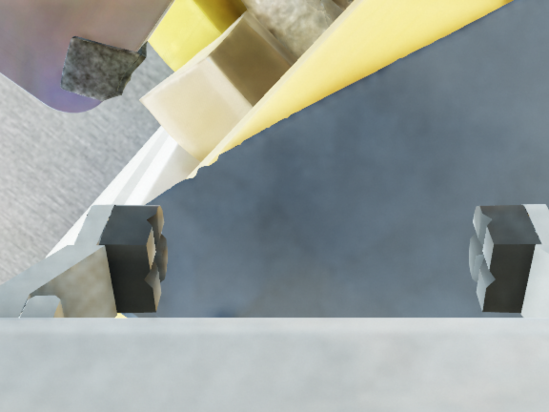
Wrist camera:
point [455, 204] or point [96, 236] in front = point [96, 236]
point [205, 78] z-depth = 66.0 cm
closest between point [380, 80] and point [461, 321] = point [461, 321]
measured depth of point [298, 164] = 34.4 cm
point [199, 111] distance to camera = 67.6 cm
